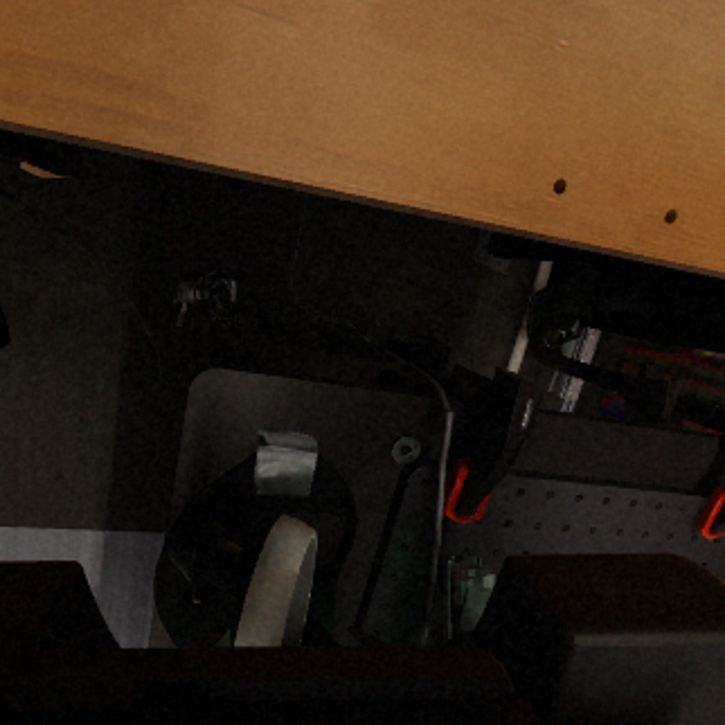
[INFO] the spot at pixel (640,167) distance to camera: 31.6 cm
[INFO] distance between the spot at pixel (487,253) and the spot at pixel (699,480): 92.7 cm
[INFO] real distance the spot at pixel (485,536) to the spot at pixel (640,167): 25.0 cm
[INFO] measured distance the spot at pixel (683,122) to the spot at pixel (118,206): 95.2 cm
